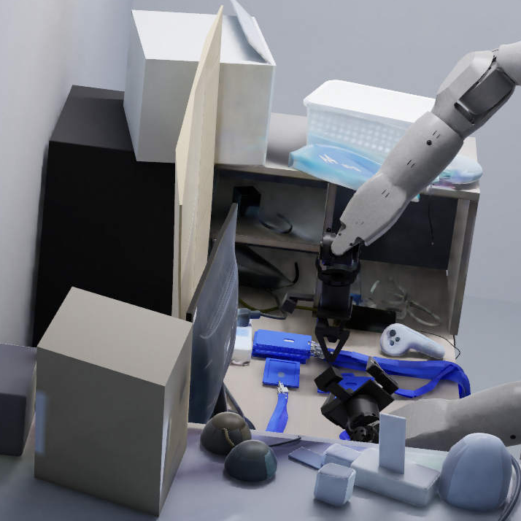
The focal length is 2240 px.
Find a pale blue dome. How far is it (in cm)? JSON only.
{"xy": [465, 479], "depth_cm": 326.2}
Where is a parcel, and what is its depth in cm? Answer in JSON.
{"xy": [120, 357], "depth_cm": 313.3}
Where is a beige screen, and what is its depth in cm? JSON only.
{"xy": [197, 133], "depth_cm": 407.3}
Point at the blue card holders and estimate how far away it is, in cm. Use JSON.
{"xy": [266, 338], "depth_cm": 448.1}
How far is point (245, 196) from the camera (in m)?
4.691
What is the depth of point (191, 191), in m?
3.985
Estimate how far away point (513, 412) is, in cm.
375.3
